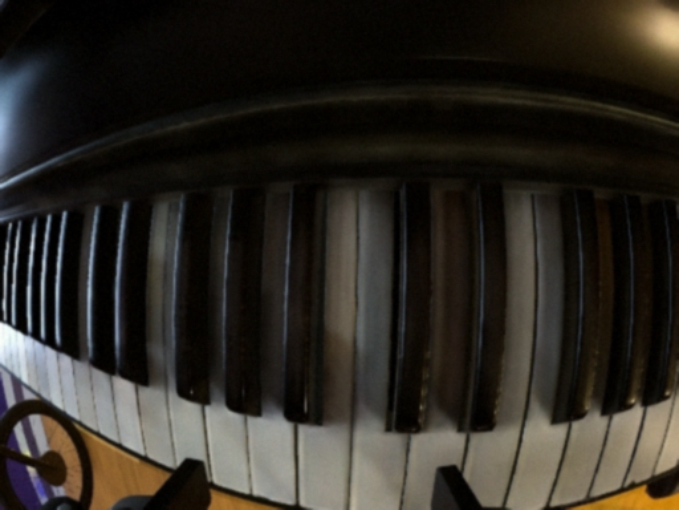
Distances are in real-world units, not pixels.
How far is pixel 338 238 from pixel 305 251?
16 millimetres

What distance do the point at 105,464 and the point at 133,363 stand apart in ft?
5.893

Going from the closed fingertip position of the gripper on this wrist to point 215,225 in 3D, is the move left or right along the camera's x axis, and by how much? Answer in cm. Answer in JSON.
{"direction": "left", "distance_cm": 4.8}

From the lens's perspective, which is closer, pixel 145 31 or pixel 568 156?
pixel 145 31

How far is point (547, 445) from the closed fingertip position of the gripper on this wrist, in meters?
0.096

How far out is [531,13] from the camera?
1.40 inches

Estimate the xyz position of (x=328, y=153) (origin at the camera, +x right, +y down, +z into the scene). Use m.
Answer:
(-0.004, -0.033, 0.099)

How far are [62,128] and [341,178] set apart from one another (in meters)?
0.094

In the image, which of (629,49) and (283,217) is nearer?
(629,49)

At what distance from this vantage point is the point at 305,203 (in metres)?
0.116

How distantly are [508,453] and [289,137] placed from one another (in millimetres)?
147

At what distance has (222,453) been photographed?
12.5cm

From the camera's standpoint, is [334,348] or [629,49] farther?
[334,348]

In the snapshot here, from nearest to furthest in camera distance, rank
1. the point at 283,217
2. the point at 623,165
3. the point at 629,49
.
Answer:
the point at 629,49
the point at 623,165
the point at 283,217

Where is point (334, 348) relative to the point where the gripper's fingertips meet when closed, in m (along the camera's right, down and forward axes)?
(0.006, -0.050, 0.014)

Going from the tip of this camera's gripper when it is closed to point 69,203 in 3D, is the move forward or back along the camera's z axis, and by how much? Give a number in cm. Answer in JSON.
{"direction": "forward", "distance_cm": 3.3}

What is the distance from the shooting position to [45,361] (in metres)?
0.161

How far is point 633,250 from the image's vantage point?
0.290 ft

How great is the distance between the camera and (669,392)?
0.075 m

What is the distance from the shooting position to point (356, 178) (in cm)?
10.9

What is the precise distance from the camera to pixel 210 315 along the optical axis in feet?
0.432

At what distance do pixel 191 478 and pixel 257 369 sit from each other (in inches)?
2.14

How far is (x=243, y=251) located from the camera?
0.391 feet

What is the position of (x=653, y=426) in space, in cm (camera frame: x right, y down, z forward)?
(15.4, 8.4, 8.3)

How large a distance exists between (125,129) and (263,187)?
6.3 cm

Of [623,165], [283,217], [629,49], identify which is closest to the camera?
[629,49]

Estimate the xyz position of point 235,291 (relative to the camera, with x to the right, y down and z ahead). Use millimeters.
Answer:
(-40, 14, 118)
